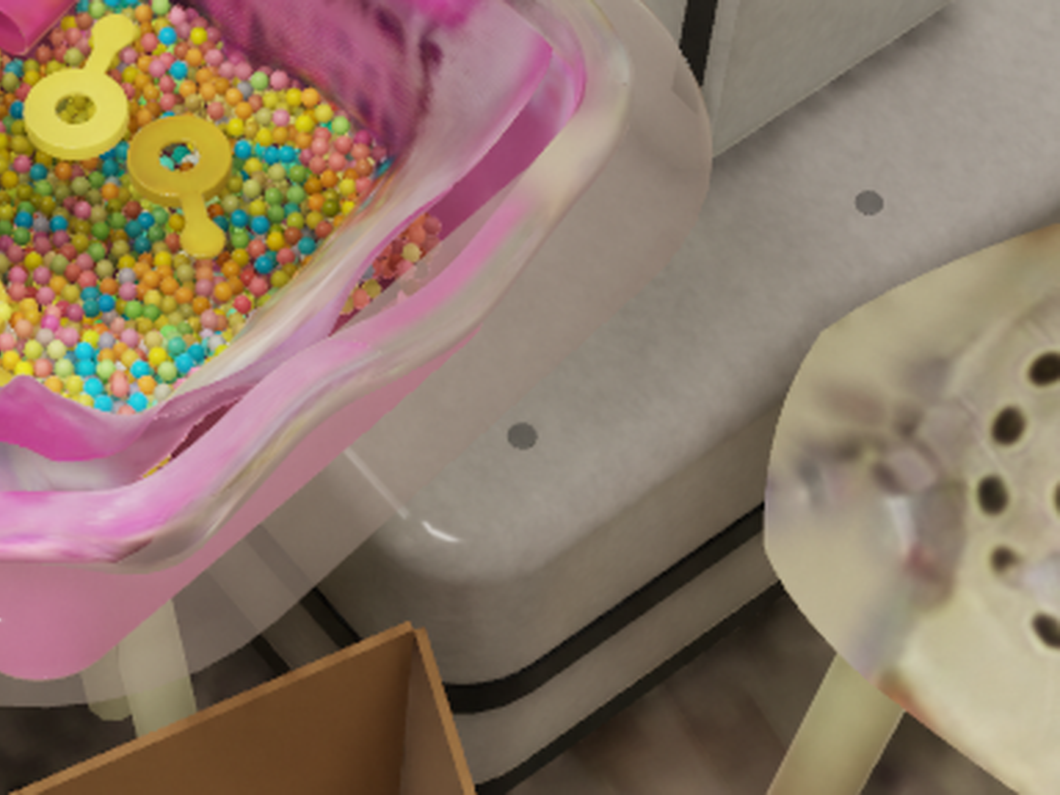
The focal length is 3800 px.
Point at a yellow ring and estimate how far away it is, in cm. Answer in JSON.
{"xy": [213, 164], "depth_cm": 117.5}
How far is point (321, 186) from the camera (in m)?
1.175
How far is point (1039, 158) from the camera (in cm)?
157.9
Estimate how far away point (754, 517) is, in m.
1.611
